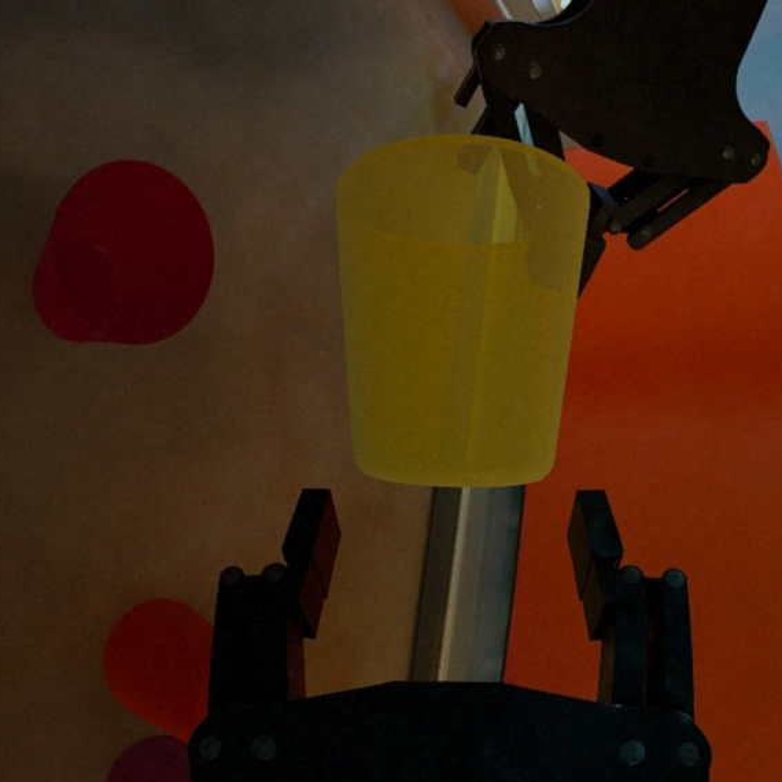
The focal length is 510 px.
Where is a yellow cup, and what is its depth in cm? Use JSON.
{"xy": [476, 297], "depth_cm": 11.0}
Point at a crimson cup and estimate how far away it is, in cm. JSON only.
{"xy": [115, 243], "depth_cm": 21.1}
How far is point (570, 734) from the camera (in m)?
0.07
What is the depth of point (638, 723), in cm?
6.9
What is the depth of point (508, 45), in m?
0.10
